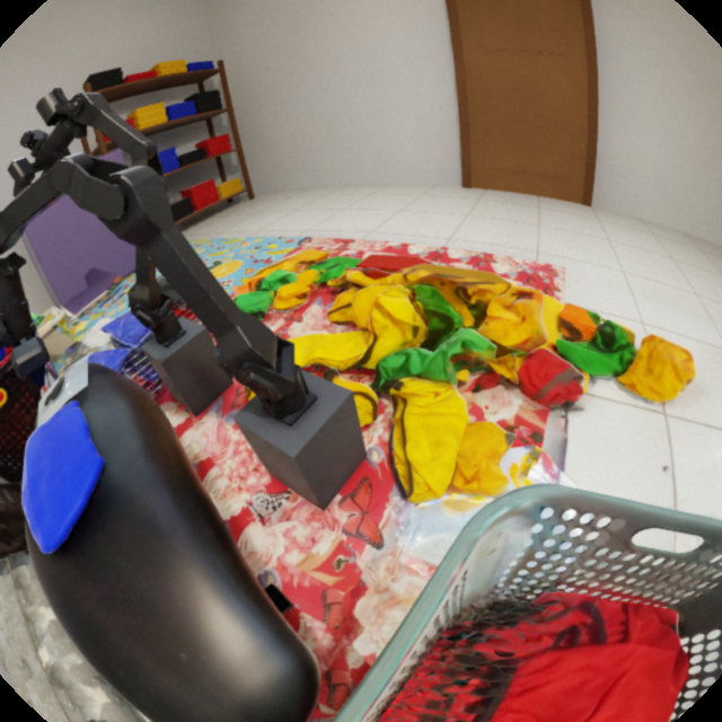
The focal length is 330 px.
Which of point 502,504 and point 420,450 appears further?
point 420,450

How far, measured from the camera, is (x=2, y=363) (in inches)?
18.76

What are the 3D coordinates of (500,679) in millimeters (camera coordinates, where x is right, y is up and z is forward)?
(144, -329, 204)

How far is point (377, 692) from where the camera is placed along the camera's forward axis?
0.137 m

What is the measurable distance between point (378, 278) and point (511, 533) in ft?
2.672

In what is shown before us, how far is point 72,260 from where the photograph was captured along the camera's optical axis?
4.543ft

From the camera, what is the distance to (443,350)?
67.8 centimetres

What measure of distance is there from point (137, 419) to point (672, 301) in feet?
5.409

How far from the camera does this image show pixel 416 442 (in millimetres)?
593

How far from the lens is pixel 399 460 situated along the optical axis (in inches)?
23.30

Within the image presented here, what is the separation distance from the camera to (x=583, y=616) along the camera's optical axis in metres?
0.245

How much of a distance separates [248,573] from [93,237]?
217.8cm

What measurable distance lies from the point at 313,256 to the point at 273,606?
1.250 metres

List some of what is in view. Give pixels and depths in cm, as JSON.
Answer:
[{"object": "amber cloth", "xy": [654, 379], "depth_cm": 60.3}, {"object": "blue cloth", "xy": [58, 489], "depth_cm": 26.5}, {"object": "grey plastic basket", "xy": [426, 616], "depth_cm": 17.2}, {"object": "wide yellow cloth", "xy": [423, 423], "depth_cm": 61.3}]

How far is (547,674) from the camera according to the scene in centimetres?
20.1

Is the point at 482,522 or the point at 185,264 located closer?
the point at 482,522

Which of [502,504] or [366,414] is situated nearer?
[502,504]

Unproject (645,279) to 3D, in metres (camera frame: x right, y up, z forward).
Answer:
(1.207, 0.346, 0.998)
